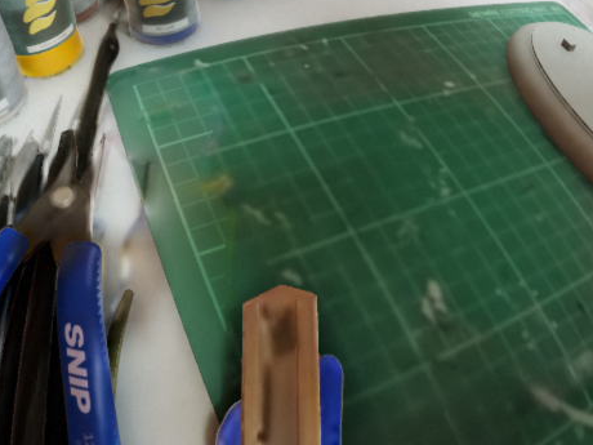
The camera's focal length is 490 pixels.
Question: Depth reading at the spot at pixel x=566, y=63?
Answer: About 21 cm.

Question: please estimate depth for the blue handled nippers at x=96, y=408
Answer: Close to 11 cm.

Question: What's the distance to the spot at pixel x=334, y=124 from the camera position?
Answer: Somewhere near 19 cm.

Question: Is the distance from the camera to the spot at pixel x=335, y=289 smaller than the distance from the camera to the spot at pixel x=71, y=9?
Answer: yep

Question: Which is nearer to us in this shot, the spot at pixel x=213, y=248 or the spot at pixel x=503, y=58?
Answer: Pretty sure it's the spot at pixel x=213, y=248.

